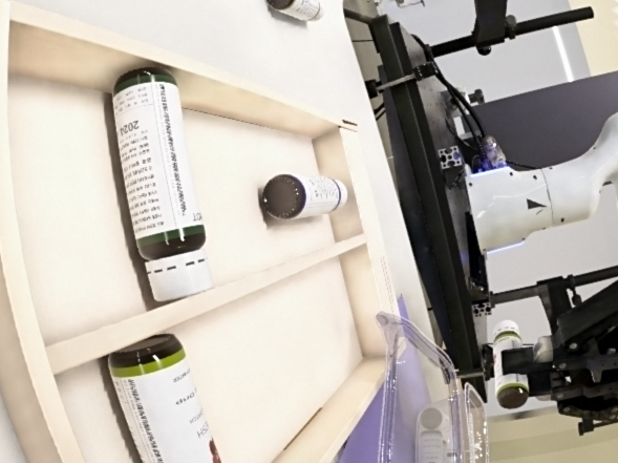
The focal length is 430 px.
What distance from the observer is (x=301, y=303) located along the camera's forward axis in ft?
0.809

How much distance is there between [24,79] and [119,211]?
0.181 ft

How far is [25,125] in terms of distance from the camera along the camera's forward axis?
4.25 inches

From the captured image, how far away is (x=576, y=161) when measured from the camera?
653 millimetres

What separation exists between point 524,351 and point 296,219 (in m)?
0.191

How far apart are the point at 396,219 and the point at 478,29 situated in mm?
558

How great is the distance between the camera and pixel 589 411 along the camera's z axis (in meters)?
0.268

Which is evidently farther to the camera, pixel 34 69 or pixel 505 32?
pixel 505 32

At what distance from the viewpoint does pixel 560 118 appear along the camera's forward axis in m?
1.700

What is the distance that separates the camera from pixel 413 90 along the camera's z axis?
58.1 centimetres

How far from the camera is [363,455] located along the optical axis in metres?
0.274

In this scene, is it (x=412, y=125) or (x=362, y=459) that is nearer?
(x=362, y=459)

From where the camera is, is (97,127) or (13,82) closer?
(13,82)

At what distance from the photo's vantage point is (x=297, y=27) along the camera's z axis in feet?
1.117

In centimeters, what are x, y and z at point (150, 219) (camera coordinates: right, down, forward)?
(-5.0, -0.3, 13.1)

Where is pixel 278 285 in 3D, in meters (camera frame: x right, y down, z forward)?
(-0.016, 0.028, 0.228)

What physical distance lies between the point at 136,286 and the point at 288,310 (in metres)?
0.105
